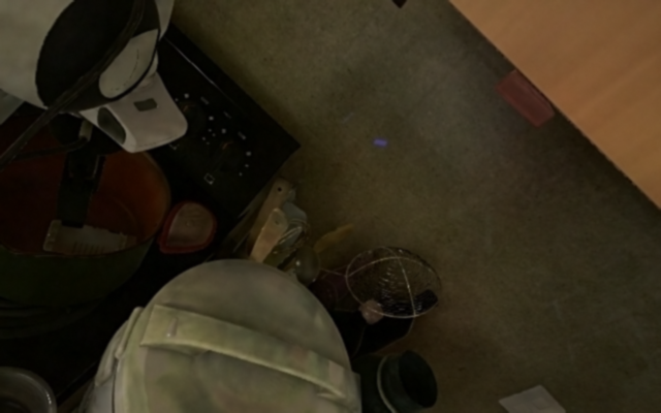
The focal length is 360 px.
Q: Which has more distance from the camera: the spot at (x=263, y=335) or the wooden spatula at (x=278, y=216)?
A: The wooden spatula at (x=278, y=216).
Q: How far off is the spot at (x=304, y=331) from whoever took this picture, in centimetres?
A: About 44.2 centimetres.
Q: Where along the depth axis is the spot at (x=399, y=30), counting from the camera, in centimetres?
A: About 49.1 centimetres.
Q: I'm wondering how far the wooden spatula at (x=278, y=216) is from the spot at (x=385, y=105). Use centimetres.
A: About 23.2 centimetres.
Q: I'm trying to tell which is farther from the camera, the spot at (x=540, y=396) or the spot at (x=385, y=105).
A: The spot at (x=540, y=396).
